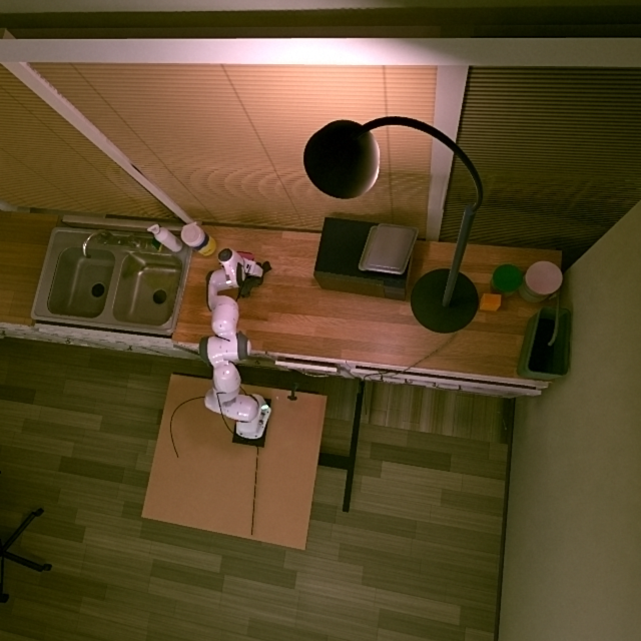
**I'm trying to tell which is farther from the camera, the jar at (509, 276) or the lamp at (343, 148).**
The jar

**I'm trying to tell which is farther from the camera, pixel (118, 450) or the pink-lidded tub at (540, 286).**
Pixel (118, 450)

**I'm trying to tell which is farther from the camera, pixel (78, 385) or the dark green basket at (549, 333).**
Pixel (78, 385)

